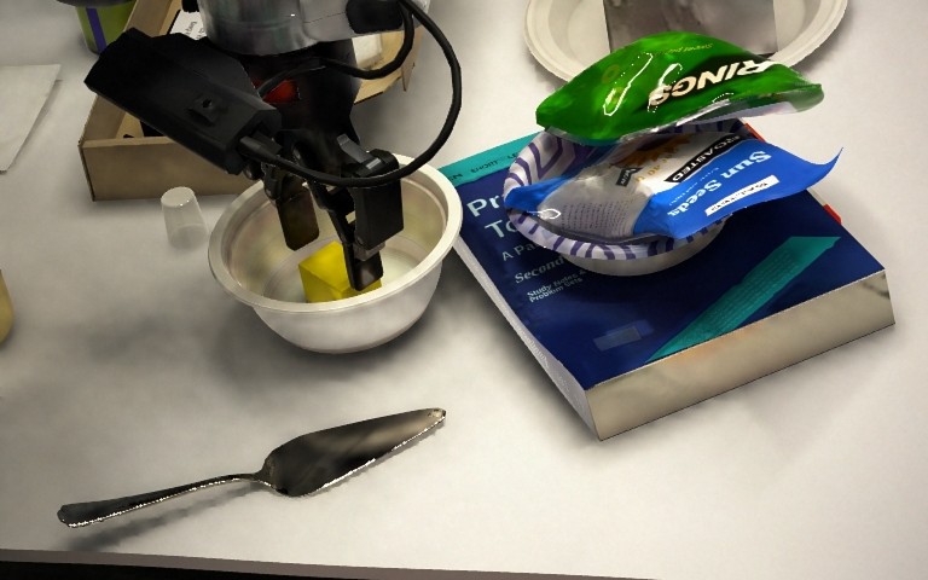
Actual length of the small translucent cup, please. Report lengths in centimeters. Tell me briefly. About 4 cm, I think.
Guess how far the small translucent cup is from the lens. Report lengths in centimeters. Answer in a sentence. It's roughly 157 cm from the lens.
